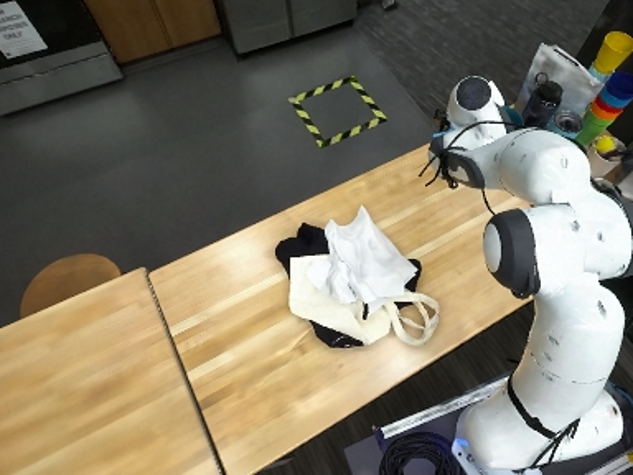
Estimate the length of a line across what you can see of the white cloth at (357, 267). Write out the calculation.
Physical span ≈ 25.7 cm
Edges: (324, 230), (386, 301)
Span in the image = √((386 − 324)² + (301 − 230)²) = 94 px
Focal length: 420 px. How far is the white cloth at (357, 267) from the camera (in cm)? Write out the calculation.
Depth = focal length × physical span ÷ span in the image = 420 × 25.7 ÷ 94 = 114.8 cm
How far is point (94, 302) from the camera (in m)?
1.124
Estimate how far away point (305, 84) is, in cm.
289.3
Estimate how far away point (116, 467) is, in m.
0.958
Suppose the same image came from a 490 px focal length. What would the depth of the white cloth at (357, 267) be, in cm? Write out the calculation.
Depth = focal length × physical span ÷ span in the image = 490 × 25.7 ÷ 94 = 134.0 cm
